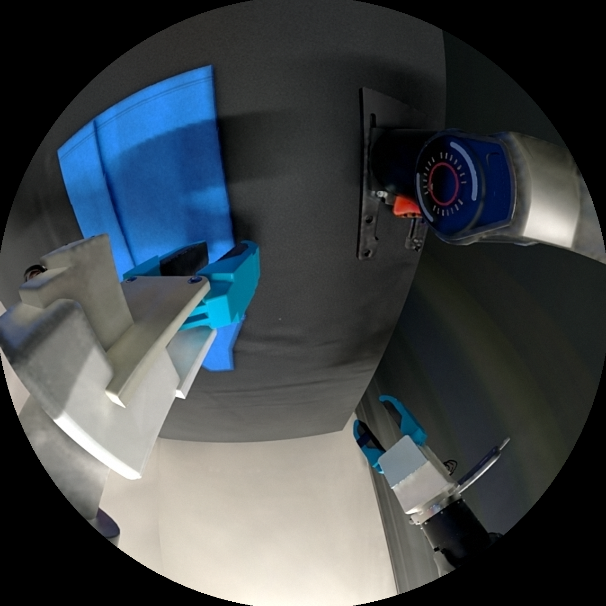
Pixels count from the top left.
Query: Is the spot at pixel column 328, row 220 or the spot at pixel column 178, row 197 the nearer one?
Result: the spot at pixel column 178, row 197
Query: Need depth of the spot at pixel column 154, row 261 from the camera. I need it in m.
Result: 0.125 m
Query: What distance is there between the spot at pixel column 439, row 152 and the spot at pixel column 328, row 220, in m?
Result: 0.159 m
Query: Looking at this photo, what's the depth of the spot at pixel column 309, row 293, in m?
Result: 0.295 m
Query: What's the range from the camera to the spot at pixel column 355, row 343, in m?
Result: 0.394 m
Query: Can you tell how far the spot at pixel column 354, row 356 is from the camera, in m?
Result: 0.429 m
